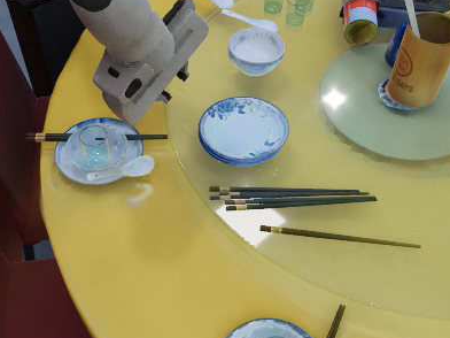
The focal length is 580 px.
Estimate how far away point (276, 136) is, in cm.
107.1
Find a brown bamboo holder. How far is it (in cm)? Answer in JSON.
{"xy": [421, 89], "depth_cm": 111.0}
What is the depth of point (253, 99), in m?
1.12
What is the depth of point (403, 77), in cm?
111.3
